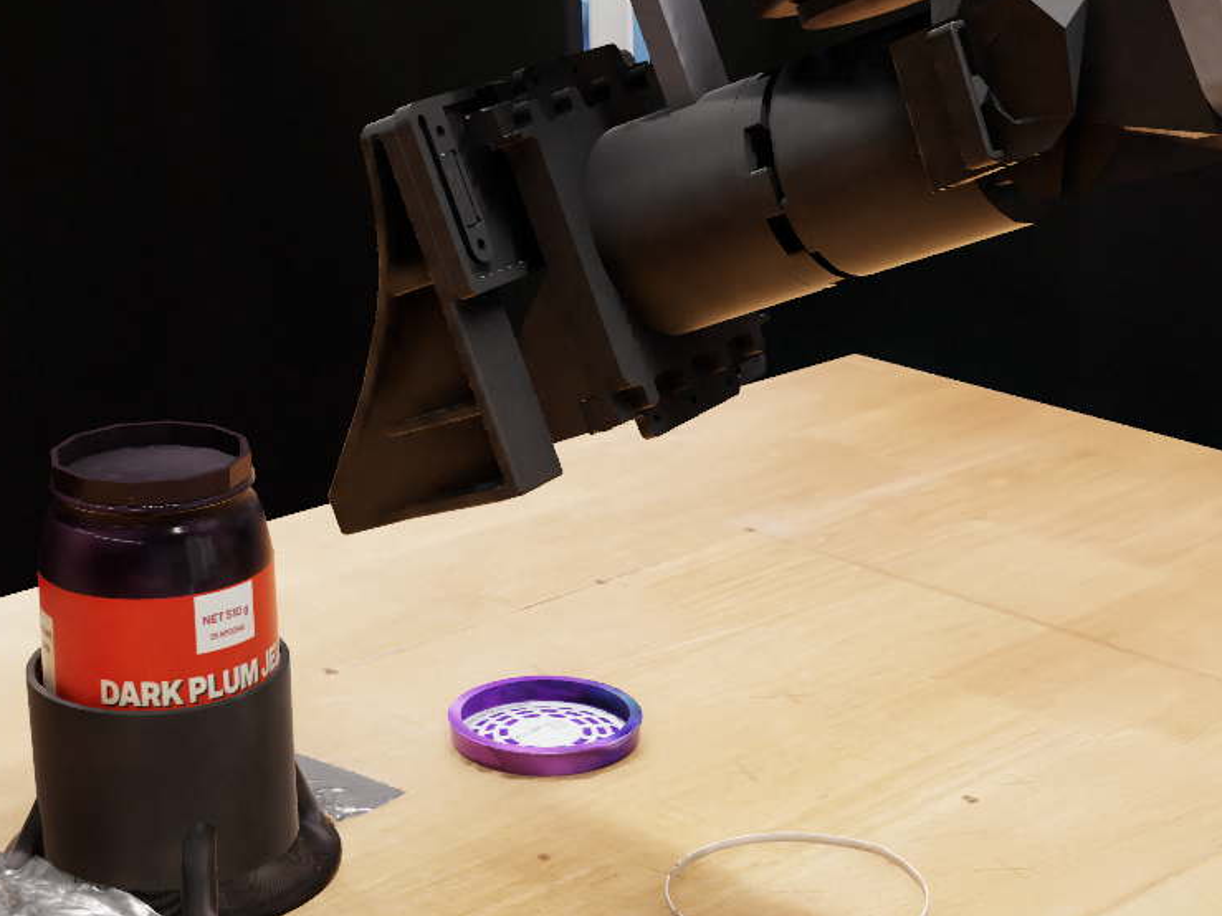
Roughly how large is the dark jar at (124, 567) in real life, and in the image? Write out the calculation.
Physical span: about 7.0 cm
Opposite edges: (38, 572), (274, 559)
Span in pixels = sqrt((274 - 38)^2 + (572 - 559)^2) = 236 px
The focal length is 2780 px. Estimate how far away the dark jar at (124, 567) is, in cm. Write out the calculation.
Depth = focal length * physical span / span in pixels = 2780 * 7.0 / 236 = 82.5 cm
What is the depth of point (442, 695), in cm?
99.1
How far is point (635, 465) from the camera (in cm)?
124.0
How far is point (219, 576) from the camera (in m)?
0.813
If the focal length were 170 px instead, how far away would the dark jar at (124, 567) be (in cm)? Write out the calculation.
Depth = focal length * physical span / span in pixels = 170 * 7.0 / 236 = 5.0 cm
